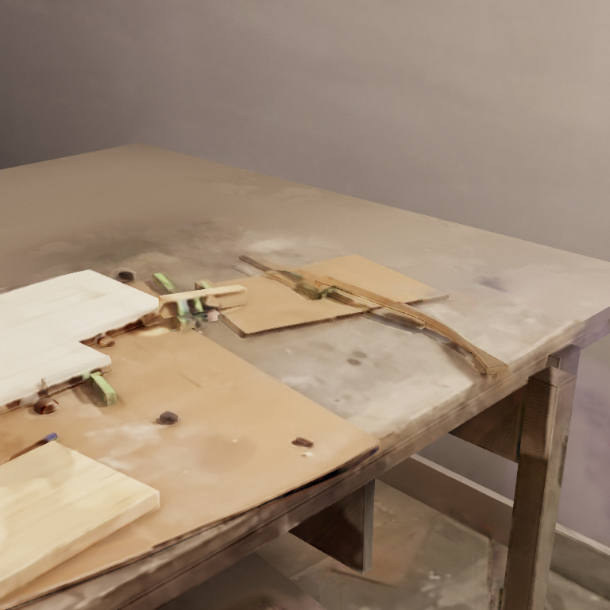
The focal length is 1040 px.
1. Estimate depth: point (x=136, y=313). In centimetres, please.
In camera coordinates, point (x=136, y=313) has a depth of 126 cm.
2. How much further away from here is the wooden stick at (x=174, y=307) than point (x=135, y=472), in centimetres?
Compared with point (x=135, y=472), the wooden stick at (x=174, y=307) is farther from the lens by 30 cm.
3. What distance is point (x=57, y=493) from the camera at, in centimetres?
Measured from the camera, point (x=57, y=493) is 87 cm away.
4. Taking the small wooden board at (x=54, y=519) as the reference, how far behind it is the green offcut at (x=166, y=281) in depth, in centimetres?
In this image, the green offcut at (x=166, y=281) is behind the small wooden board at (x=54, y=519) by roughly 54 cm.
5. Estimate depth: point (x=338, y=577). In centimetres, please.
The camera is separated from point (x=338, y=577) by 201 cm.
6. Estimate the distance between the camera and point (x=365, y=595). In centimetres, please.
The camera depth at point (x=365, y=595) is 196 cm.
